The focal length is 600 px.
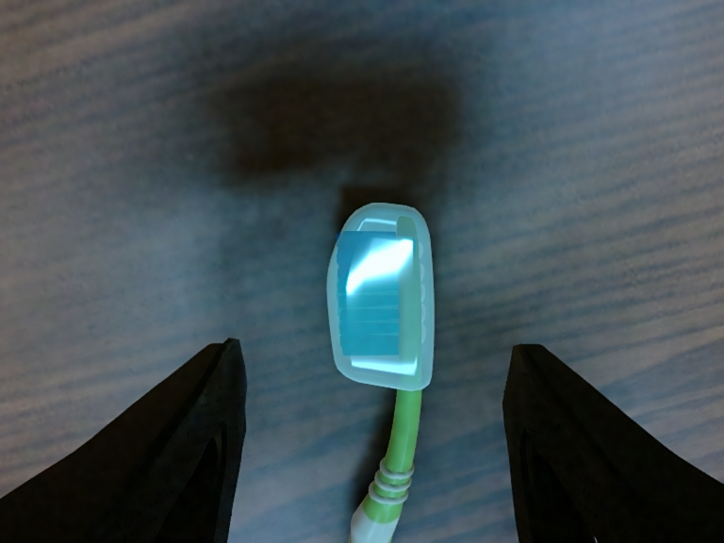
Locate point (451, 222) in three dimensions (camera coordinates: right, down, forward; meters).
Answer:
(0.020, -0.011, 0.134)

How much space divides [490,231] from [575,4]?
49 mm

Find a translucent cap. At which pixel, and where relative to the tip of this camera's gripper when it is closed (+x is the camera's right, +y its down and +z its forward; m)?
[384,335], offset (0.003, -0.003, 0.026)

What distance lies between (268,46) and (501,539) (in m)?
0.13

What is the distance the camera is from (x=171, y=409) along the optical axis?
0.224 feet

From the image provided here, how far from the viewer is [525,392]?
8.2cm

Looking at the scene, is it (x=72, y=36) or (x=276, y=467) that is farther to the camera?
(x=276, y=467)

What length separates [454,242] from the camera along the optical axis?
13.5 cm

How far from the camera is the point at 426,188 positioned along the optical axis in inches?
5.21

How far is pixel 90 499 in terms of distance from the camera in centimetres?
5.1

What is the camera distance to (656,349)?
0.14 m

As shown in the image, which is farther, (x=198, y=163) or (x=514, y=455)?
(x=198, y=163)

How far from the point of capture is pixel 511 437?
0.09 metres

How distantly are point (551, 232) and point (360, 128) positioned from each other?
4.8cm

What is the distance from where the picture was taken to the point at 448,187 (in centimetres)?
13.2

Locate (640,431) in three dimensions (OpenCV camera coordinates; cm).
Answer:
(2.9, 1.7, 6.3)

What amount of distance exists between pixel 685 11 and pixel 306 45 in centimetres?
7.8
